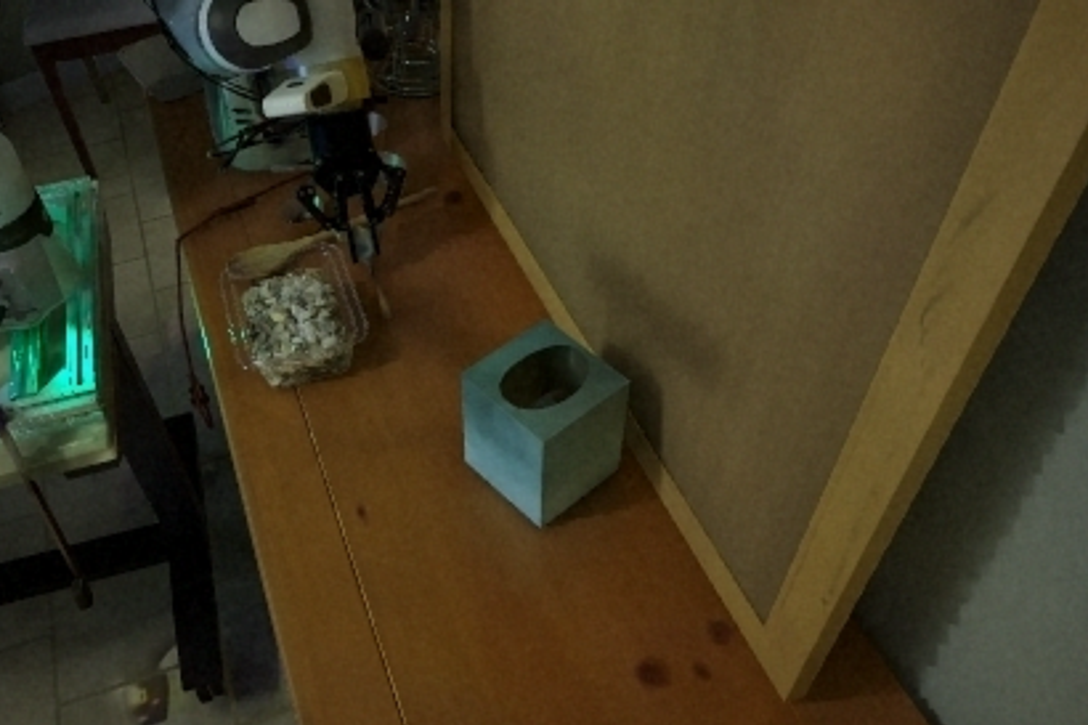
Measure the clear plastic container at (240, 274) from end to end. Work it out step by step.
Real size: about 14.3 cm
Endpoints: (231, 332), (358, 301)
Size in the image = sqrt((358 - 231)^2 + (332 - 301)^2) = 131 px
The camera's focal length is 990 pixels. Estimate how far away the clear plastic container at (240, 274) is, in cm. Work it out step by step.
Distance from the camera = focal length * real size / size in the image = 990 * 14.3 / 131 = 108.1 cm
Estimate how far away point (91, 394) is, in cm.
127.1
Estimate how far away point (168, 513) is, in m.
1.81
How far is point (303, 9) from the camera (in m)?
1.05
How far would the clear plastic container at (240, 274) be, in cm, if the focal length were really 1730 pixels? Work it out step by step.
Distance from the camera = focal length * real size / size in the image = 1730 * 14.3 / 131 = 188.8 cm
